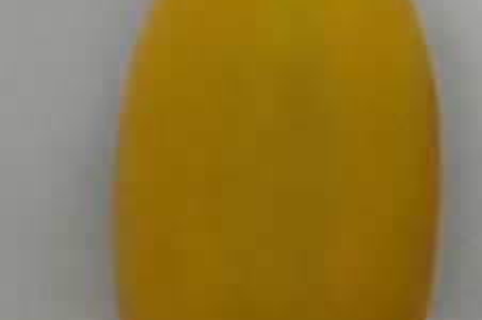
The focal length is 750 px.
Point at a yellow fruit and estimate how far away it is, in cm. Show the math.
Pixel: (308, 30)
Opposite edges: (110, 192), (441, 192)
Span in pixels = 441 - 110 = 331 px
True span ≈ 5.6 cm
Distance from the camera = focal length × true span / span in pixels = 750 × 5.6 / 331 = 12.7 cm
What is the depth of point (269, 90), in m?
0.114
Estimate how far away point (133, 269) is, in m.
0.122
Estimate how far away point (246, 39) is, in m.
0.116
